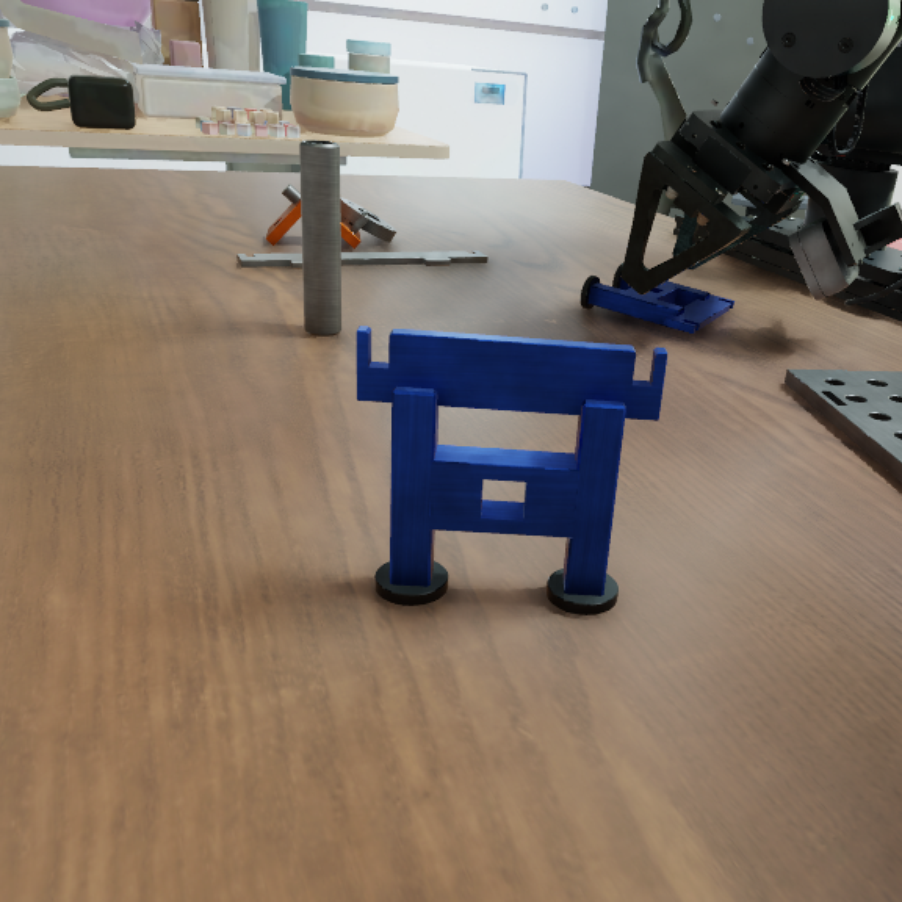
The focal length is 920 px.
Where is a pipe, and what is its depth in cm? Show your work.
Pixel: (324, 296)
Endpoints: (319, 141), (323, 336)
Span in the image = √((323 − 319)² + (336 − 141)²) = 195 px
Actual span ≈ 10.1 cm
Distance = focal length × actual span / span in the image = 920 × 10.1 / 195 = 47.7 cm
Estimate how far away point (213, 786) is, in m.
0.20
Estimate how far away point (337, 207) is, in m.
0.48
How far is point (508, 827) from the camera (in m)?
0.20
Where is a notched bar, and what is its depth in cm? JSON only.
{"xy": [417, 259], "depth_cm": 67.8}
